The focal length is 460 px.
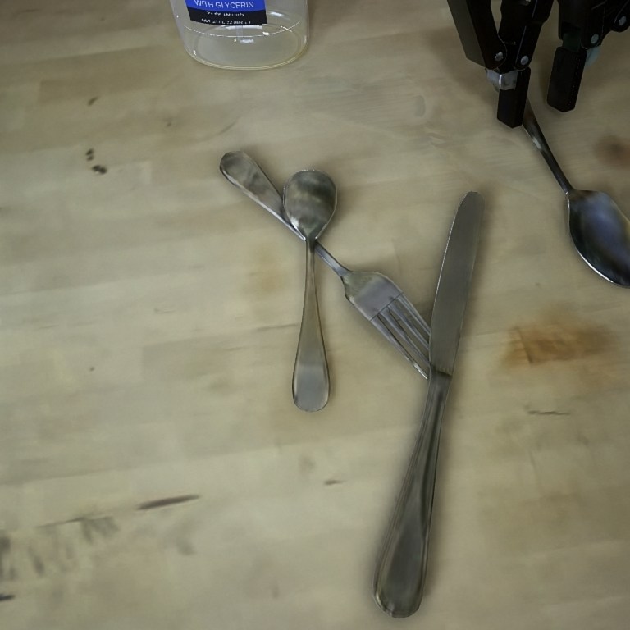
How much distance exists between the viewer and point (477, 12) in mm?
254

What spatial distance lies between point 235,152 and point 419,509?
0.838 feet

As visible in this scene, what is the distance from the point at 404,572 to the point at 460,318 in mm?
138

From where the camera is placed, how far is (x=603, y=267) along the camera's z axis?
0.28 meters

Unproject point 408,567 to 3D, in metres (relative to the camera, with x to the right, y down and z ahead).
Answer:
(0.045, 0.121, 0.220)

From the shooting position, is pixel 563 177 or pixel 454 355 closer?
pixel 454 355

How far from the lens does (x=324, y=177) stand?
30.5cm

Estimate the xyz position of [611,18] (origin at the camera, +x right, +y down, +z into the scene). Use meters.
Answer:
(0.182, -0.182, 0.281)

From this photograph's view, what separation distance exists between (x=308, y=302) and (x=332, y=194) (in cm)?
7.5

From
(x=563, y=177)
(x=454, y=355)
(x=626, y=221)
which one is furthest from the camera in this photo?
(x=563, y=177)

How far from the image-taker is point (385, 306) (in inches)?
10.41

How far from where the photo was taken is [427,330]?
0.872 feet

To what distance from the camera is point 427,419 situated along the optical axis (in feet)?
0.81

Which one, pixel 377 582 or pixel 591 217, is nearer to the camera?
pixel 377 582

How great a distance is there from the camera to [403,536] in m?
0.22

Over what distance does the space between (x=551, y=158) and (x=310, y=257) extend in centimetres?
18.0

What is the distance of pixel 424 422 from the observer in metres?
0.25
